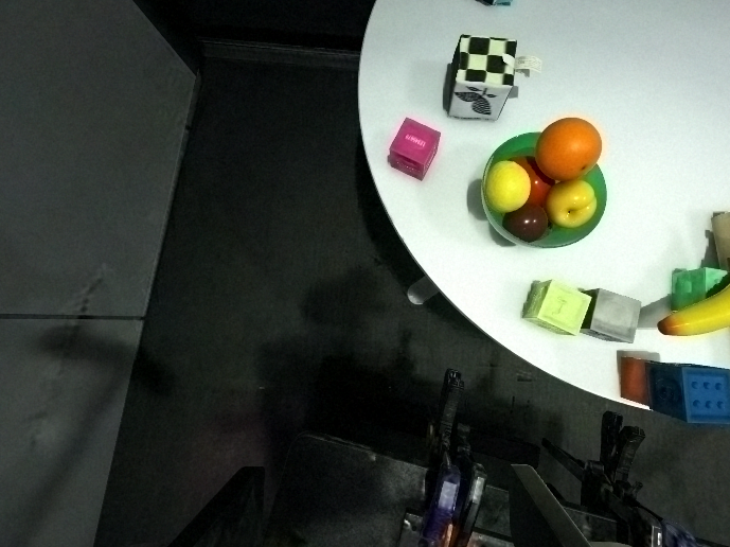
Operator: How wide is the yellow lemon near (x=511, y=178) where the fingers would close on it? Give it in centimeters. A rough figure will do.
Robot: Approx. 5cm.
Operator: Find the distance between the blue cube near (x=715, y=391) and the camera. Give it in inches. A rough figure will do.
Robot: Approx. 13in.
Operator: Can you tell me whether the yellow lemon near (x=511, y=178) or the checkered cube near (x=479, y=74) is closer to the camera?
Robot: The yellow lemon.
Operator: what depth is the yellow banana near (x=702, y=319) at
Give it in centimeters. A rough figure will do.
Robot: Approx. 38cm.
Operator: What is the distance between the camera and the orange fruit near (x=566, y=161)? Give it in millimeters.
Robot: Approx. 363mm.
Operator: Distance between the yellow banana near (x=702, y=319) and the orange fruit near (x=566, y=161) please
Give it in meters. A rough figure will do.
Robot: Approx. 0.24m.
